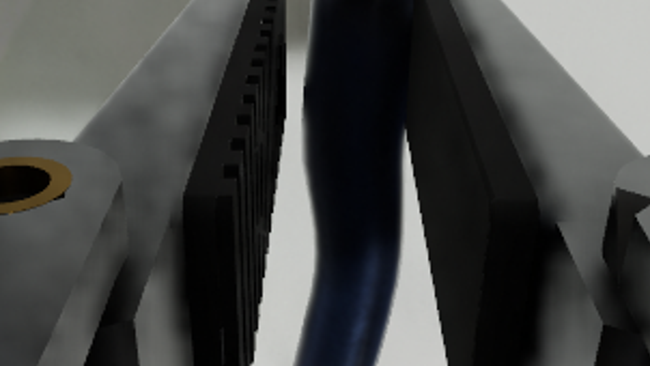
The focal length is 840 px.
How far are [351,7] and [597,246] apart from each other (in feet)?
0.201

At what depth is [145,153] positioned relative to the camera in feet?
0.178

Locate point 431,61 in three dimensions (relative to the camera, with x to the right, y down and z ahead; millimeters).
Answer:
(11, -12, 83)

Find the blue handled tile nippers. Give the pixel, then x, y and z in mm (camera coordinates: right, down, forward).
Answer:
(338,315), at (2, 19, 119)

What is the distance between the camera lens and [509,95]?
0.213ft

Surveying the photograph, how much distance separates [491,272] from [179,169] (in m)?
0.021

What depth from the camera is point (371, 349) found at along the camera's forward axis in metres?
0.122

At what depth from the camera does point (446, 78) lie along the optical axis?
0.236ft

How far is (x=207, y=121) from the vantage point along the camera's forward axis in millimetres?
62

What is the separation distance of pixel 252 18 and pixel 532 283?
45 millimetres

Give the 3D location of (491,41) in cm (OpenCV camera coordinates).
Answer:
(1.5, -1.3, 7.6)

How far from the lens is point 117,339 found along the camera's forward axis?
0.039m

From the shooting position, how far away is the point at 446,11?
88 mm

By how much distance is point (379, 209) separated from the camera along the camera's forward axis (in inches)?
4.42

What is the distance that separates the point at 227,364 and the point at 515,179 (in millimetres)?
23
